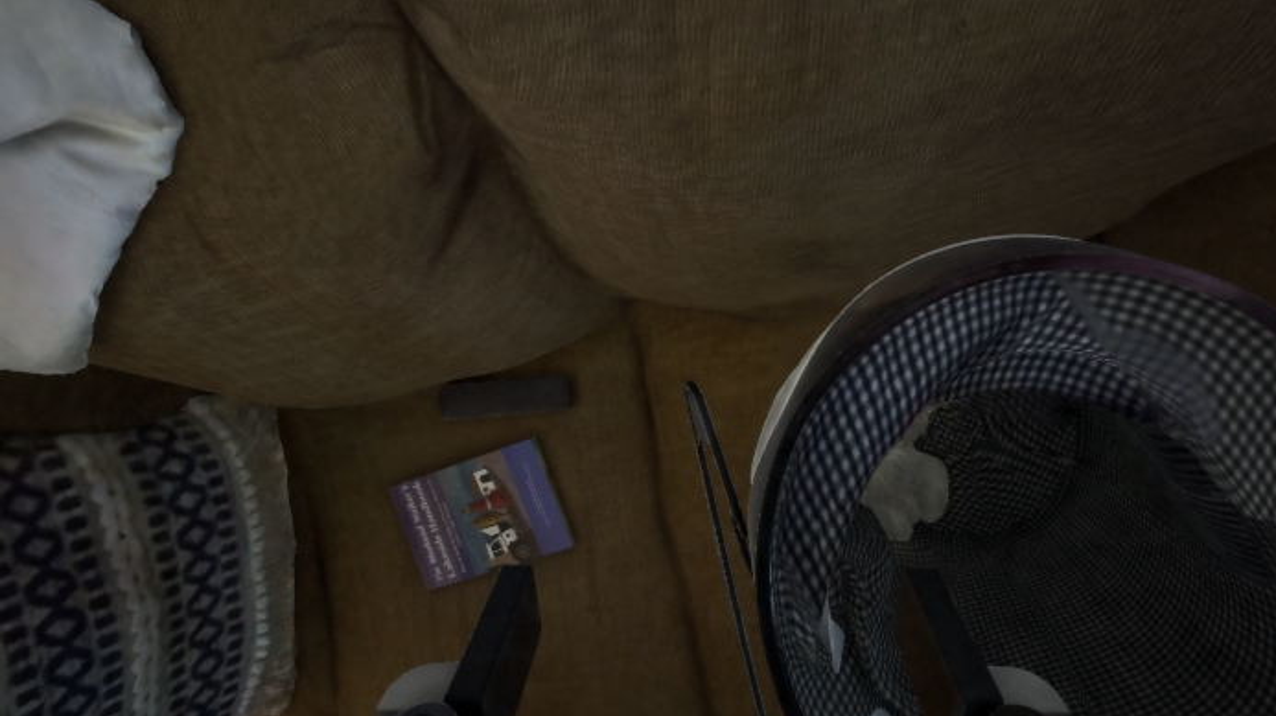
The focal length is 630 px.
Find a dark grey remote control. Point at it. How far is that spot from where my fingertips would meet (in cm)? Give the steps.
Where the fingertips would meet: pixel (717, 561), depth ≈ 16.1 cm
Dark grey remote control: pixel (483, 394), depth ≈ 80.8 cm
Ahead = object depth − fingertip depth = 80.8 − 16.1 = 64.7 cm
Right of the fingertips ≈ -29.1 cm
Down from the fingertips ≈ -2.8 cm
Straight-line distance = √(ahead² + right² + down²) = √(64.7² + (-29.1)² + (-2.8)²) = 71.0 cm
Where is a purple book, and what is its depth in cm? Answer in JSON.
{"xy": [485, 490], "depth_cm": 83.6}
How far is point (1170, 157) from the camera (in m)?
0.416
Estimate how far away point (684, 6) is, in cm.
34.0
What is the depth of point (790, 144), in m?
0.389
